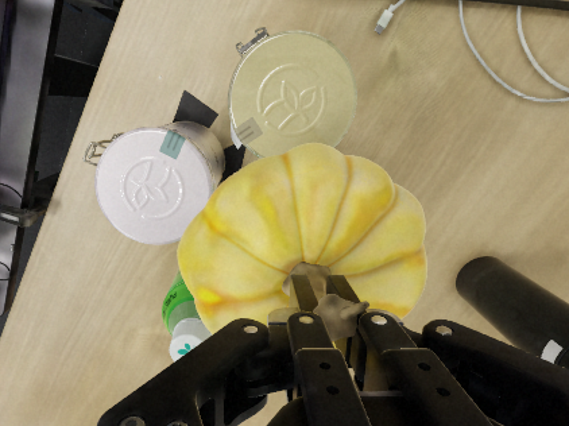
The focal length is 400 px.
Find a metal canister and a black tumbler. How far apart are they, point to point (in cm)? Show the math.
Metal canister: at (310, 77), depth ≈ 27.7 cm
Black tumbler: at (558, 326), depth ≈ 34.3 cm
Offset across the image ≈ 29.3 cm
Depth offset = 34.3 - 27.7 = 6.6 cm
Straight-line distance = √(offset across the image² + depth offset²) = √(29.3² + 6.6²) = 30.0 cm
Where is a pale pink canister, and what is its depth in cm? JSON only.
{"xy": [146, 171], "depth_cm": 30.2}
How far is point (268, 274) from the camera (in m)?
0.192
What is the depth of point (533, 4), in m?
0.393
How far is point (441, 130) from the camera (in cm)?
44.4
